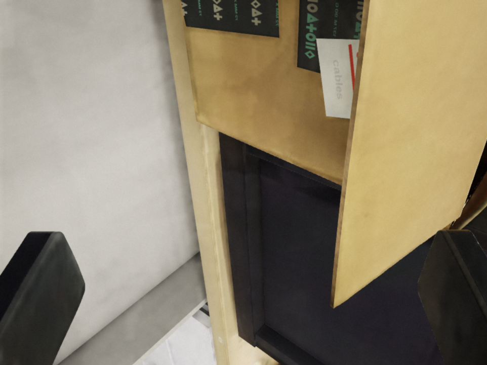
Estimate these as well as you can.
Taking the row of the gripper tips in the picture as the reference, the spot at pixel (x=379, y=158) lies above it.
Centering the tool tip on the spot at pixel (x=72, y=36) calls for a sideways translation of 20.4 centimeters to the left.
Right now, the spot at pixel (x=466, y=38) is 11.4 centimeters from the gripper tips.
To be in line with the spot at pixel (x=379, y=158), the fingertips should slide 4.9 centimeters to the right.
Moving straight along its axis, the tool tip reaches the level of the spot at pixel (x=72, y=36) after 37.8 centimeters.
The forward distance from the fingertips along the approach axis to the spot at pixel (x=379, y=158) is 5.1 centimeters.
